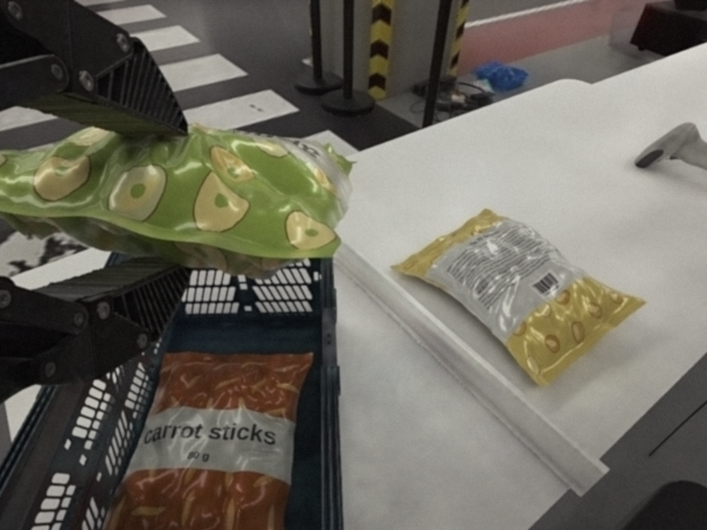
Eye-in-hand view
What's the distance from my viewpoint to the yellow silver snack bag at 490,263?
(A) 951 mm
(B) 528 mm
B
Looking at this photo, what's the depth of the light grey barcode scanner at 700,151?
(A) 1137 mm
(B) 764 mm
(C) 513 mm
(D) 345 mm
B
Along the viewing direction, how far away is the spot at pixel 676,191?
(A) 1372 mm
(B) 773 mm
B
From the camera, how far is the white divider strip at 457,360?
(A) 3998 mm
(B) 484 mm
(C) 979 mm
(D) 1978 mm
B
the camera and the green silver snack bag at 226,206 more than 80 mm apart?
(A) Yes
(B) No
A
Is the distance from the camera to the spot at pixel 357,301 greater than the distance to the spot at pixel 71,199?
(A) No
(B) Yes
B
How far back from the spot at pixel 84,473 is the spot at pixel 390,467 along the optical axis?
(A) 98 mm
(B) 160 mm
A
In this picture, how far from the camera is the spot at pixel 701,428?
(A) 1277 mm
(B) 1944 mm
A
